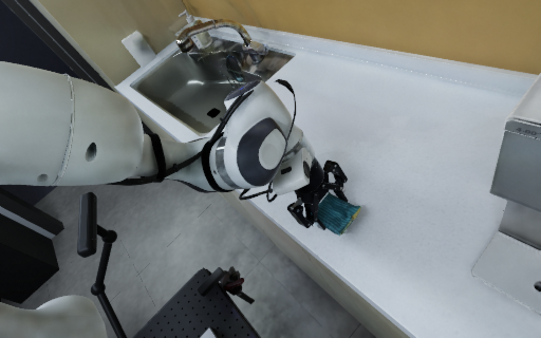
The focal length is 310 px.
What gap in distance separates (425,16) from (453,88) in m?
0.201

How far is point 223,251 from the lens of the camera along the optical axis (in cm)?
183.6

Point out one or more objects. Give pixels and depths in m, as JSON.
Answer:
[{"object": "faucet", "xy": [252, 50], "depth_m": 1.288}, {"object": "drip tray", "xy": [517, 280], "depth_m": 0.503}]

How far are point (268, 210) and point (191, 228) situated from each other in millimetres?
1368

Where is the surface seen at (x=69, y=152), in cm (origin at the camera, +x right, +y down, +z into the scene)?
(-17.7, -1.4, 27.3)

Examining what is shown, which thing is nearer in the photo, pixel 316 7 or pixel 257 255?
pixel 316 7

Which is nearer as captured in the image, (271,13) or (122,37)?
(271,13)

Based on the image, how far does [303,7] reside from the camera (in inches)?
43.16

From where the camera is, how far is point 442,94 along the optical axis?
0.830 meters

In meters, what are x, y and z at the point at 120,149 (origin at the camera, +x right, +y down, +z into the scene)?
(-0.148, -0.019, 0.306)

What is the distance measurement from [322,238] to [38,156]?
0.568 meters

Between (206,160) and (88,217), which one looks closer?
(206,160)

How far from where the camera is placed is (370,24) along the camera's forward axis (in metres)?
0.936

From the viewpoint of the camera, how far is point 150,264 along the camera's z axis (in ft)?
6.524

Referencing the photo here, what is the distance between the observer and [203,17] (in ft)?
5.772

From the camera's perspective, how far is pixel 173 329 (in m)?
0.839

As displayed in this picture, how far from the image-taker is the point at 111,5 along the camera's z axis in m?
1.590

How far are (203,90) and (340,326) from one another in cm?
140.8
